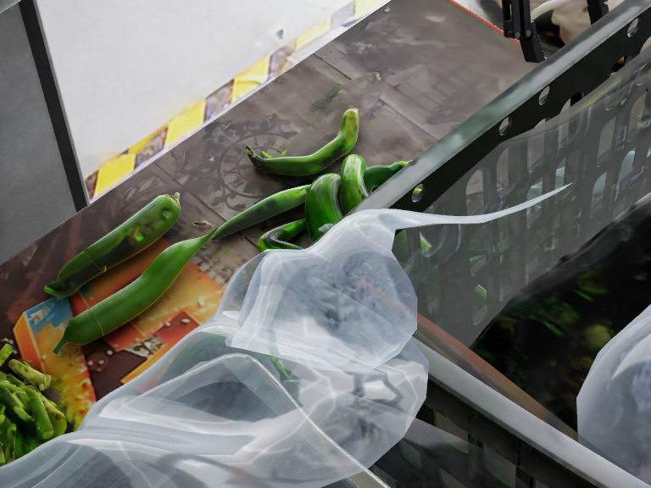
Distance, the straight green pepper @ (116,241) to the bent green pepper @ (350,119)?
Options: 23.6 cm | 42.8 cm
23.6 cm
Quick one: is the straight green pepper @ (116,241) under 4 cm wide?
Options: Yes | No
Yes
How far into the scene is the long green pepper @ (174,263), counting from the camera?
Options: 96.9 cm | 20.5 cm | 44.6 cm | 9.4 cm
96.9 cm
